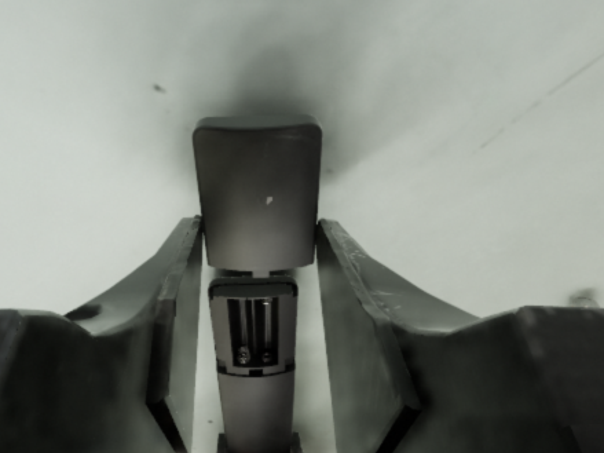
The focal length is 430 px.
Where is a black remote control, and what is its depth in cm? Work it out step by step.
Pixel: (252, 406)
Edges: (216, 370), (295, 370)
Size in the image = 295 - 216 = 79 px
Physical size ≈ 3.8 cm
Depth = focal length × physical size / size in the image = 430 × 3.8 / 79 = 20.7 cm
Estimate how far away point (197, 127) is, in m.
0.124
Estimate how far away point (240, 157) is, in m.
0.126
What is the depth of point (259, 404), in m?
0.220
